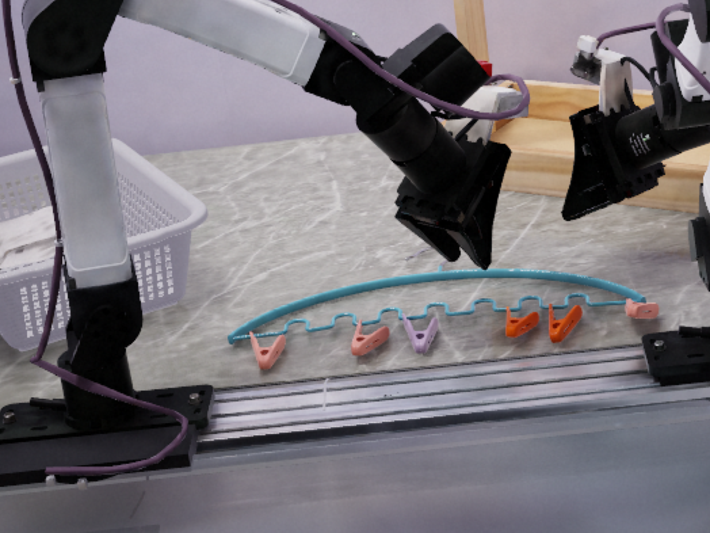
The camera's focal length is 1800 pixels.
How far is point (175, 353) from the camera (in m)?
1.820
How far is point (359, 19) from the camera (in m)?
2.343
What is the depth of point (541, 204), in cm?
210.0
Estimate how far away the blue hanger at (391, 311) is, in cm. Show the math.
Real size: about 40.4 cm
Edge pixels: (239, 325), (632, 289)
Size in pixels = sqrt((632 - 239)^2 + (325 - 289)^2) = 395 px
Depth = focal length * real size / size in pixels = 1800 * 40.4 / 395 = 184.1 cm
